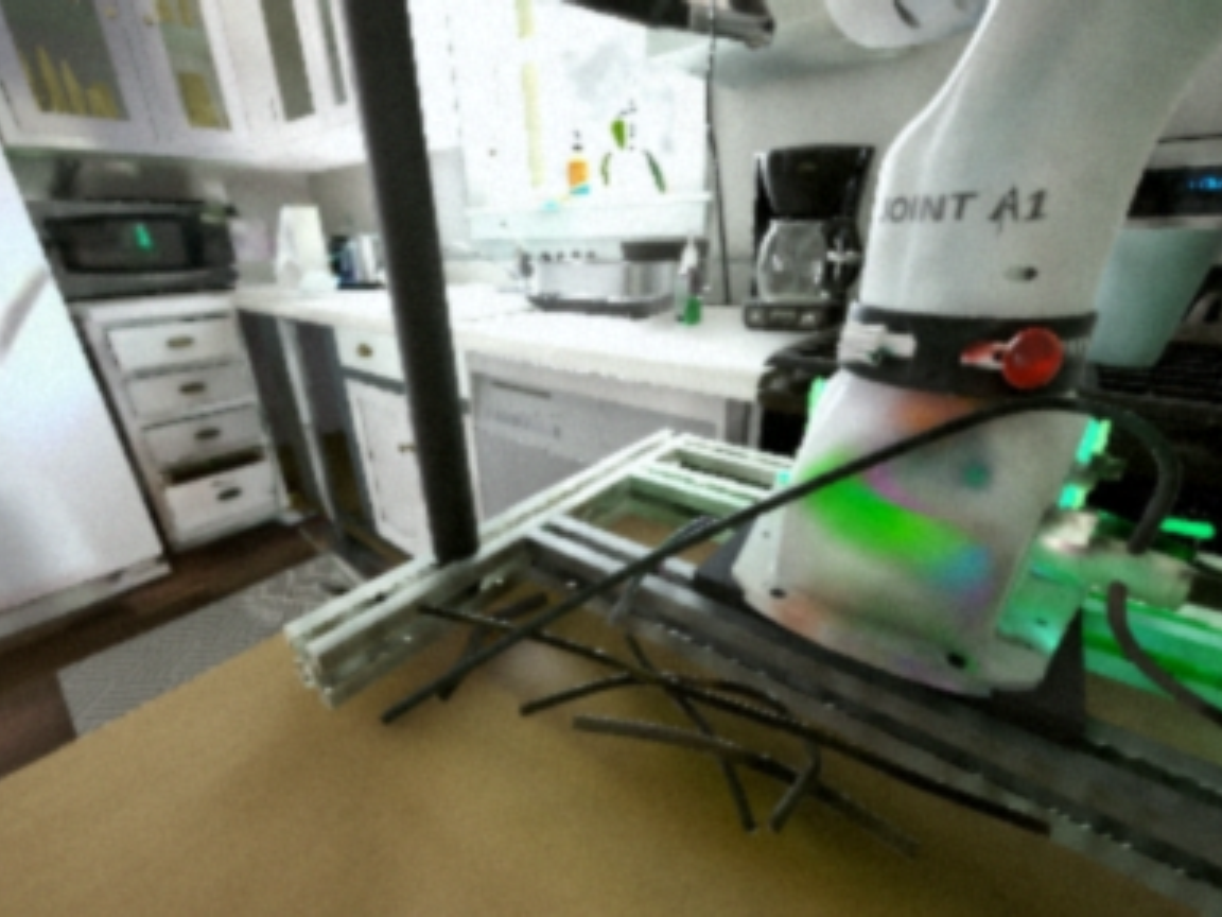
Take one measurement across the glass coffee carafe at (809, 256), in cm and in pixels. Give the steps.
True size ≈ 13.5 cm
Opposite edges: (809, 222), (809, 302)
Size in pixels = 302 − 222 = 80 px
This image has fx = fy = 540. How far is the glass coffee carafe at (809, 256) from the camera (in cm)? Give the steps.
Depth = focal length × true size / size in pixels = 540 × 13.5 / 80 = 91.1 cm
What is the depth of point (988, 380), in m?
0.253
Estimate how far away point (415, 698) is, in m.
0.256
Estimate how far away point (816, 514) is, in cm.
26.5
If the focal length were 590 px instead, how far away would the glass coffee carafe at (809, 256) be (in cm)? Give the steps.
Depth = focal length × true size / size in pixels = 590 × 13.5 / 80 = 99.6 cm
